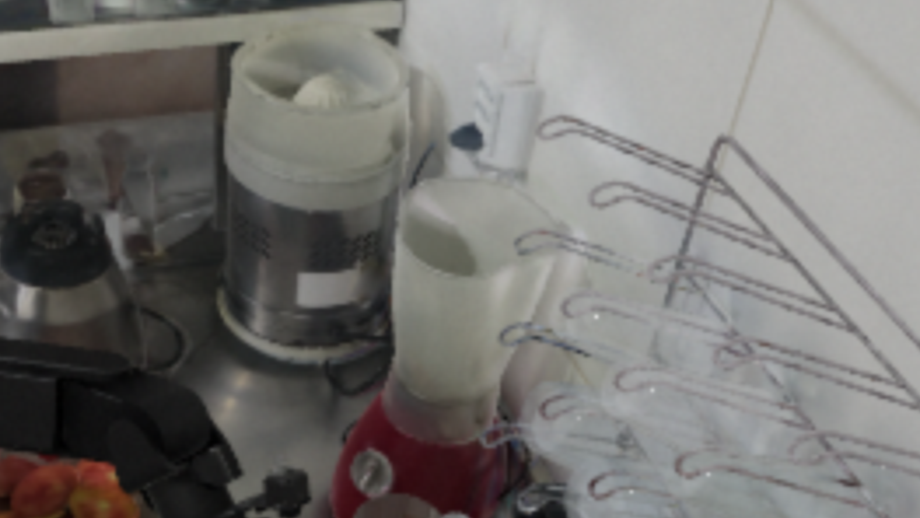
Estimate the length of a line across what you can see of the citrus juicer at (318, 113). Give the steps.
Physical size: about 18.9 cm
Opposite edges: (227, 113), (408, 113)
Apparent size = 408 - 227 = 181 px
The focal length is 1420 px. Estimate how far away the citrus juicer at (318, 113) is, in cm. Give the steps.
Distance from the camera = focal length * physical size / apparent size = 1420 * 18.9 / 181 = 148.3 cm
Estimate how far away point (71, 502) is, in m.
1.44
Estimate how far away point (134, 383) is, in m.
1.10
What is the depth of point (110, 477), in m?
1.48
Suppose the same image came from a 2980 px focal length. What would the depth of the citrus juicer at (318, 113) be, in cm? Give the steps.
Distance from the camera = focal length * physical size / apparent size = 2980 * 18.9 / 181 = 311.2 cm
